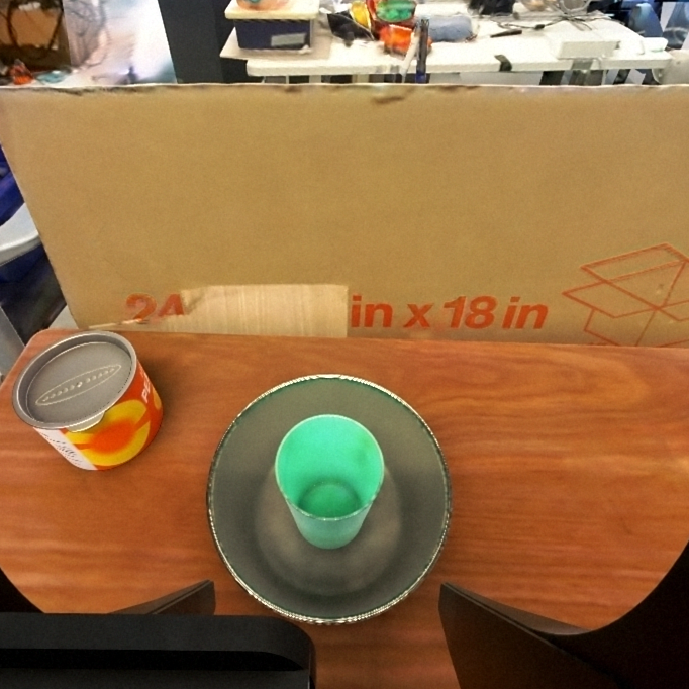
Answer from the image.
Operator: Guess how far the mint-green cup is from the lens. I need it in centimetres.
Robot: 25.1
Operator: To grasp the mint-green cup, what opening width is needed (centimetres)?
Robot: 4.8
